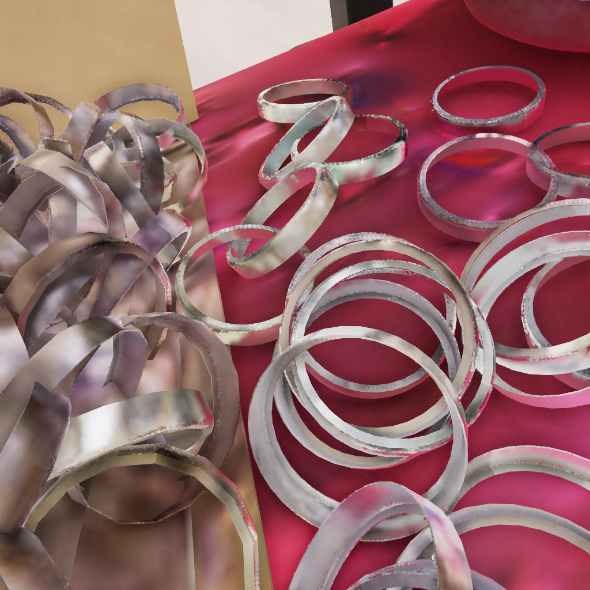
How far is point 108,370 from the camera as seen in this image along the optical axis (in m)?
0.188

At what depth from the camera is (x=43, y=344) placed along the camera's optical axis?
0.631ft

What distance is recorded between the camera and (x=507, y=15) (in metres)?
0.336

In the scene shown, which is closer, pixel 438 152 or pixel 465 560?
pixel 465 560

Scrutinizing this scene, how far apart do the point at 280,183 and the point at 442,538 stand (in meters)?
0.202

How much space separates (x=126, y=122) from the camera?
24.7cm

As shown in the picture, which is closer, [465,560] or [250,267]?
[465,560]

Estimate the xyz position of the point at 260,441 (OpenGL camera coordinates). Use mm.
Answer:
(-12, -50, -167)

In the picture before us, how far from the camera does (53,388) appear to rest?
0.403ft

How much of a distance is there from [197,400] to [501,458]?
104mm

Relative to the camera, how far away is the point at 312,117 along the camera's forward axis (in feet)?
1.023

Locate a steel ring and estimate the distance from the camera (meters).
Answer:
(453, 481), 0.151 meters

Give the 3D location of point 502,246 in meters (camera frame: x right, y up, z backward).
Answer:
(0.087, 0.020, -0.205)

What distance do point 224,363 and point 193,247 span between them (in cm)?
7.9

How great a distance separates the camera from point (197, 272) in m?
0.259

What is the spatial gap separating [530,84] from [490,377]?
0.245 m

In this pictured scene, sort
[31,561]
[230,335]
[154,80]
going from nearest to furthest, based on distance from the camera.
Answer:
[31,561]
[230,335]
[154,80]

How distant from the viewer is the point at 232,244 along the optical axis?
265mm
